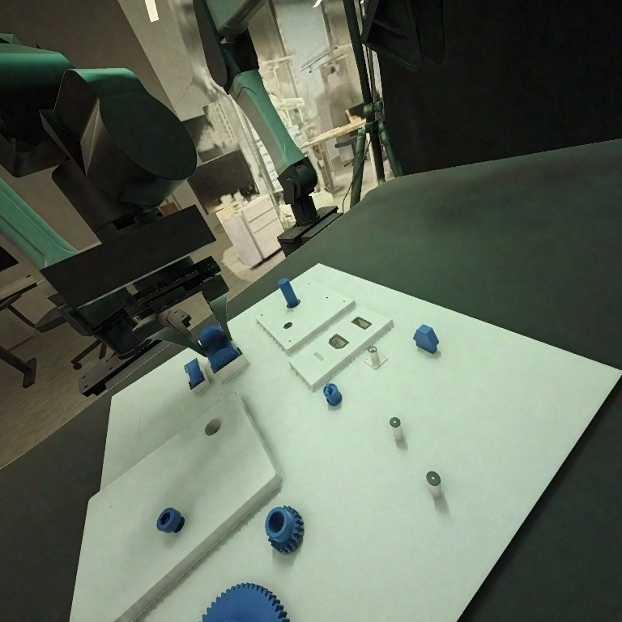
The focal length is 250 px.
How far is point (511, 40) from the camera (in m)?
0.857
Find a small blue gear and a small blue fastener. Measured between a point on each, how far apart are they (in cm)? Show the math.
Small blue gear: pixel (282, 524), depth ≈ 17.2 cm
Small blue fastener: pixel (165, 519), depth ≈ 17.8 cm
Difference in the image plane ≈ 8.3 cm
Depth difference = 17.8 - 17.2 = 0.6 cm
Total distance = sqrt(difference in the image plane^2 + depth difference^2) = sqrt(8.3^2 + 0.6^2) = 8.3 cm
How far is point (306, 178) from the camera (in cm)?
60.3
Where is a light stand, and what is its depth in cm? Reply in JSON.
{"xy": [368, 110], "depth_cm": 75.5}
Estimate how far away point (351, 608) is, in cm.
13.4
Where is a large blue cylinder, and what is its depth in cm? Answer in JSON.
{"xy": [220, 355], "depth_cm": 29.2}
